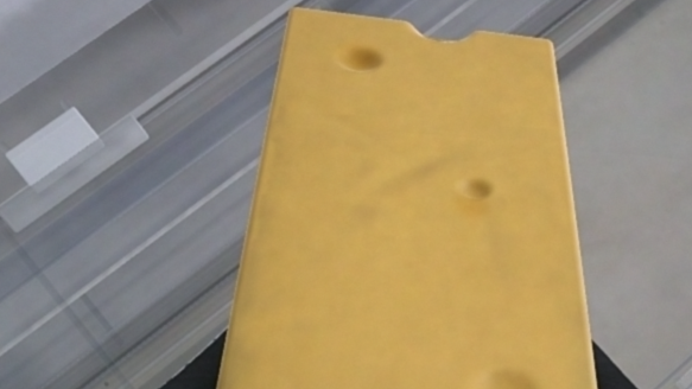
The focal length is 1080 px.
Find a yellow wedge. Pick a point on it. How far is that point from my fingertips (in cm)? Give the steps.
Where the fingertips would meet: at (406, 374), depth: about 12.5 cm
Yellow wedge: at (361, 300), depth: about 10.1 cm
Ahead = object depth - fingertip depth = 10.1 - 12.5 = -2.4 cm
Right of the fingertips: about -0.3 cm
Down from the fingertips: about -1.0 cm
Total distance = sqrt(ahead^2 + right^2 + down^2) = sqrt((-2.4)^2 + (-0.3)^2 + (-1.0)^2) = 2.6 cm
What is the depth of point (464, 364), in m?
0.096
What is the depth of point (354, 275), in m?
0.103
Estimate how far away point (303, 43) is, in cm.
13.3
